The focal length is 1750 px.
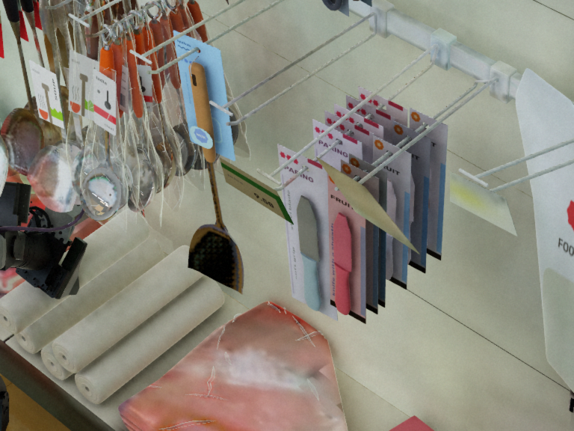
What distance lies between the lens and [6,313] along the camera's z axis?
2753 millimetres

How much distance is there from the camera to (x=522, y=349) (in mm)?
2450

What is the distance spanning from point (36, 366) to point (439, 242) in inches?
36.07

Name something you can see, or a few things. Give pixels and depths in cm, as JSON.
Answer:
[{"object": "blue carded spatula", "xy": [214, 263], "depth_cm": 244.7}, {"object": "white roll", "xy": [158, 288], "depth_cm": 283.7}, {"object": "bagged ladle", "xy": [98, 162], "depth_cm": 233.8}]

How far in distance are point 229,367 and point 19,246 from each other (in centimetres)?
39.5

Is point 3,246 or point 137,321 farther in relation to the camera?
point 137,321

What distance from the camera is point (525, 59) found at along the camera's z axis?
2.127m

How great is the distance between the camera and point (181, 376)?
2.753m

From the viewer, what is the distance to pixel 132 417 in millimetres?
2713

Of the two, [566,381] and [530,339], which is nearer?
[566,381]

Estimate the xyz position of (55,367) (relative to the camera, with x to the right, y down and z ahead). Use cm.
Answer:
(-37.1, 24.3, 281.5)

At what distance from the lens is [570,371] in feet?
6.855

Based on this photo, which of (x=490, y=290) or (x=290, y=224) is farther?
(x=490, y=290)

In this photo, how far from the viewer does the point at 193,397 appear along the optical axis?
8.912ft

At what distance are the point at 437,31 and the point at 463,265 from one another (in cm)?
41.9

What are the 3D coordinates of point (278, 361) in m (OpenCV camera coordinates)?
(-0.014, 0.230, 2.765)

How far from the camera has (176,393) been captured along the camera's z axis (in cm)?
272.9

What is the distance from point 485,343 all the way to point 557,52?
22.44 inches
